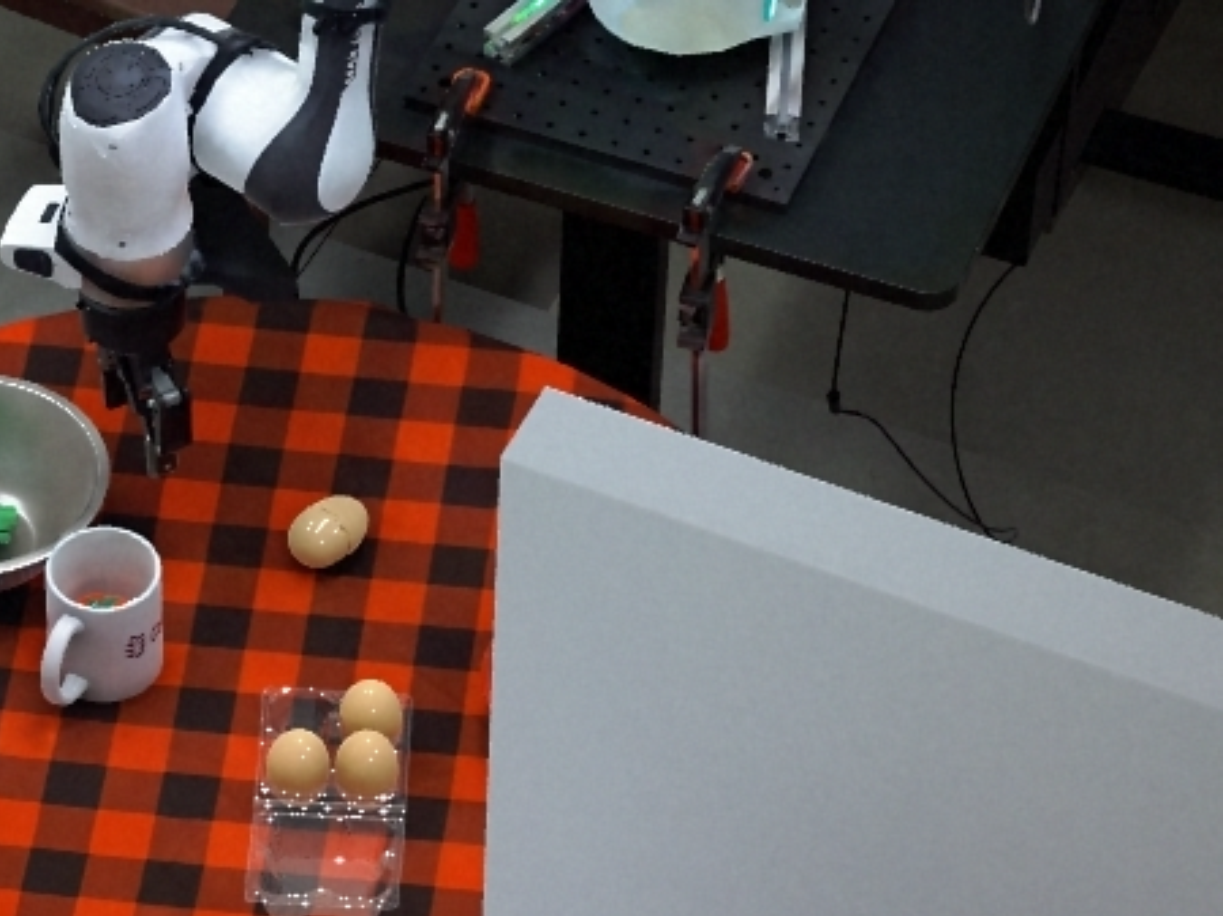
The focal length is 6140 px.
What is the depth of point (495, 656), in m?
2.474
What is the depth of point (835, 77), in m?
4.607
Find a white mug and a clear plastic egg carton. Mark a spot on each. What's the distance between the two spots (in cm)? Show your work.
White mug: pixel (74, 664), depth ~ 434.4 cm
Clear plastic egg carton: pixel (322, 860), depth ~ 426.2 cm
Gap in the image plane ~ 22.2 cm
Depth gap = 434.4 - 426.2 = 8.2 cm
Total distance = sqrt(gap in the image plane**2 + depth gap**2) = sqrt(22.2**2 + 8.2**2) = 23.7 cm
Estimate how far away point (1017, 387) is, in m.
5.622
